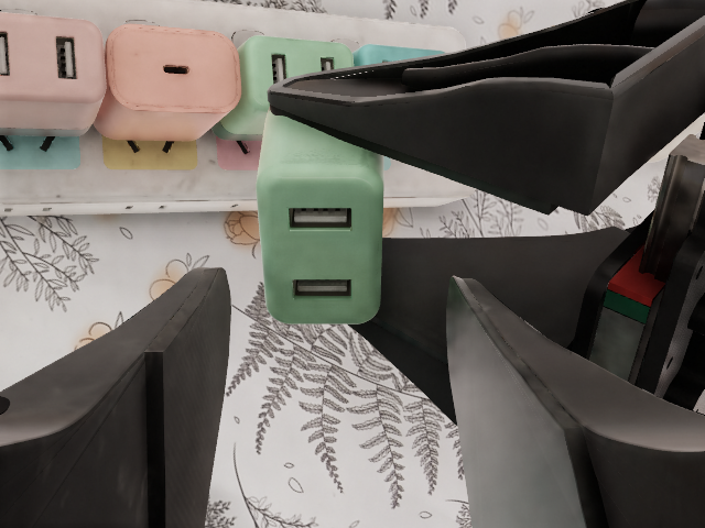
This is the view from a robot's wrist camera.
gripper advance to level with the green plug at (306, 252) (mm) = 10
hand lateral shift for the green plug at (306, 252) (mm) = 6 to the left
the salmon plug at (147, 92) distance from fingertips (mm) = 121
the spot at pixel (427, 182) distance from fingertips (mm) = 191
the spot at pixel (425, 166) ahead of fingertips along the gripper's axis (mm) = 15
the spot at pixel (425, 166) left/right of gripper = right
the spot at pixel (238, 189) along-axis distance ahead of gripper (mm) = 108
